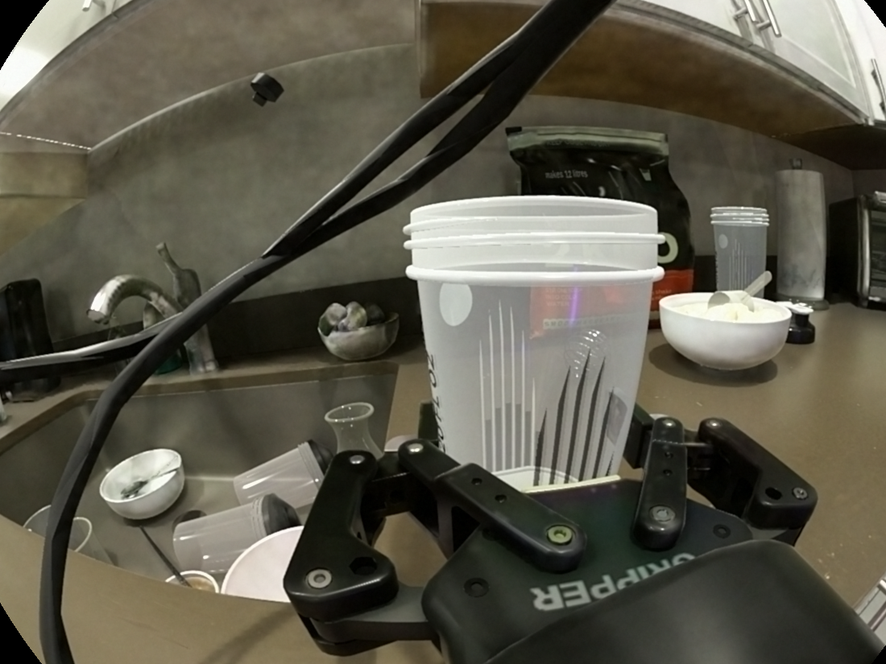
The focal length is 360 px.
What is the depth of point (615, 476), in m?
0.094
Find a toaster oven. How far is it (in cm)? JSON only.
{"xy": [863, 266], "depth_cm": 45.1}
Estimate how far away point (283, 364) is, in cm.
53.3
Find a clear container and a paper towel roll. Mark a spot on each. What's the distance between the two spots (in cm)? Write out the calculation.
Clear container: at (523, 407), depth ≈ 10.0 cm
Paper towel roll: at (809, 234), depth ≈ 49.2 cm
Difference across the image ≈ 76.4 cm
Depth difference = 49.2 - 10.0 = 39.2 cm
Total distance = √(difference across the image² + depth difference²) = √(76.4² + 39.2²) = 85.9 cm
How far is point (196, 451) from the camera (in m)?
0.515
